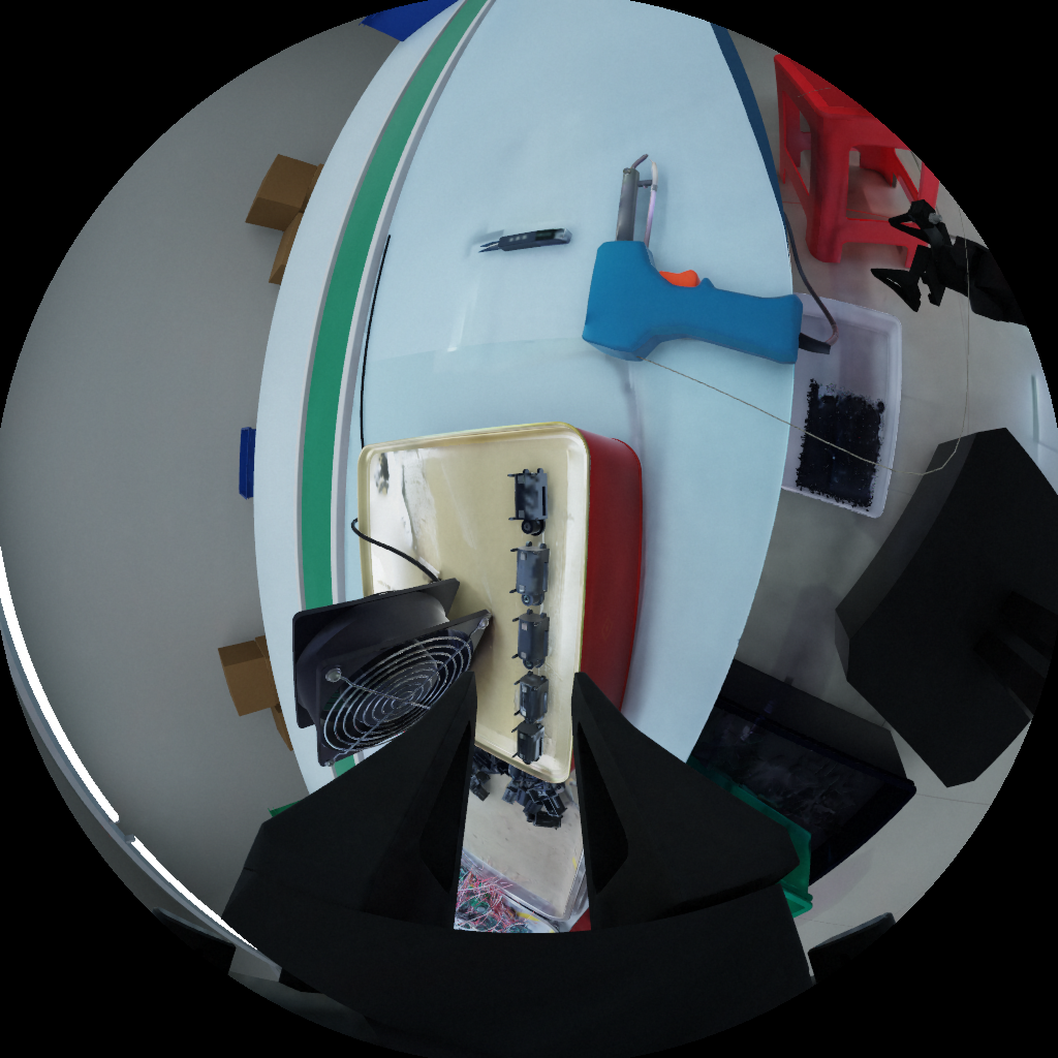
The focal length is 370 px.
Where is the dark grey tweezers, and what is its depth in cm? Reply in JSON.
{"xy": [562, 232], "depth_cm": 23.1}
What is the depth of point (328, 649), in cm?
17.4
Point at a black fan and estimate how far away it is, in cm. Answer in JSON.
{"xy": [338, 668], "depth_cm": 15.1}
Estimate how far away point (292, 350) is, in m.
0.636
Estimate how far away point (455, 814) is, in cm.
7.2
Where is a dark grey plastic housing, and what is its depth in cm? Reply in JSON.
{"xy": [533, 654], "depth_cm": 20.5}
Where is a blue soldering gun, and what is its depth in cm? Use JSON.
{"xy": [661, 311], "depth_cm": 18.4}
